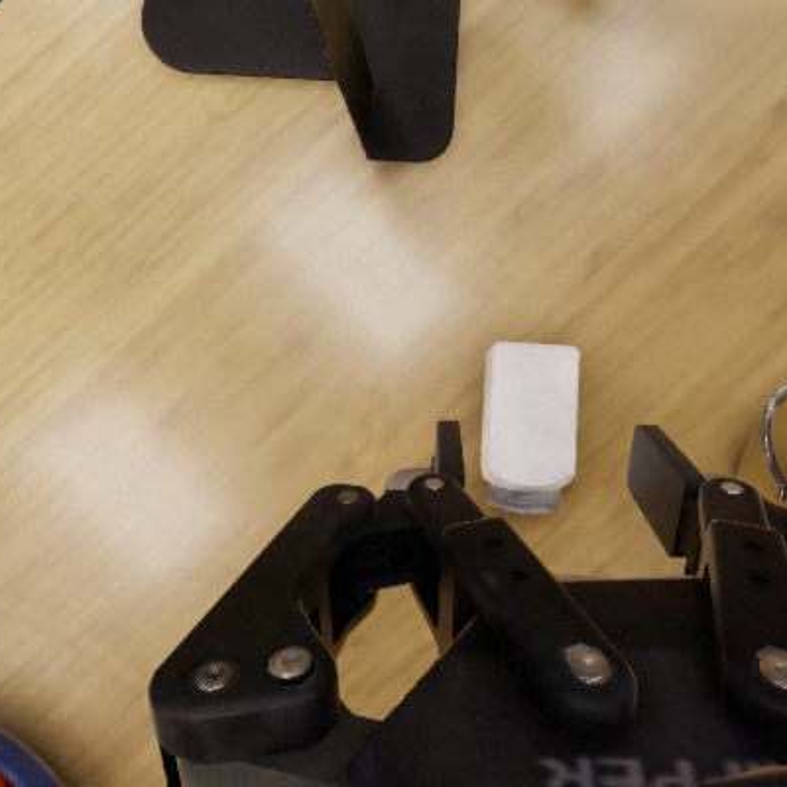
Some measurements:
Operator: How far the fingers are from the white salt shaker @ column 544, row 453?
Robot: 0.047 metres
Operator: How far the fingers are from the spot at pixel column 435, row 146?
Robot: 0.155 metres
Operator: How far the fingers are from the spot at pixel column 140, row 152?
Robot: 0.225 metres
